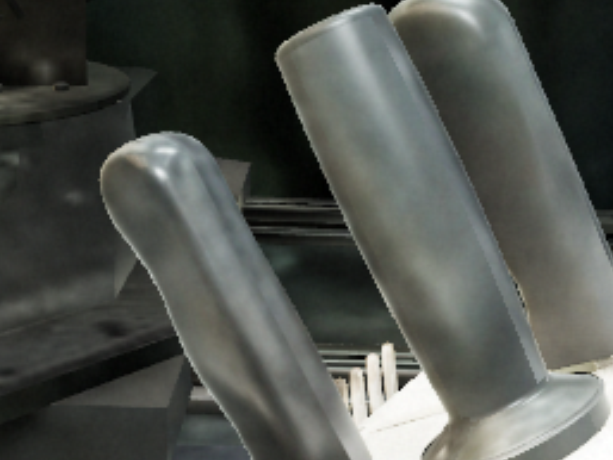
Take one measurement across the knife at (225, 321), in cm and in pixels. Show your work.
Physical size ≈ 1.5 cm
Opposite edges: (182, 345), (283, 290)
Size in pixels = √((283 - 182)² + (345 - 290)²) = 115 px
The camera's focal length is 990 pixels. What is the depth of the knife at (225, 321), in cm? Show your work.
Depth = focal length × physical size / size in pixels = 990 × 1.5 / 115 = 12.9 cm
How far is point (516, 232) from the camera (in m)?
0.129
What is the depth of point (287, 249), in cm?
51.7
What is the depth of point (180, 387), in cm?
33.1
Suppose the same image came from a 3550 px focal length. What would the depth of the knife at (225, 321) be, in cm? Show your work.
Depth = focal length × physical size / size in pixels = 3550 × 1.5 / 115 = 46.3 cm
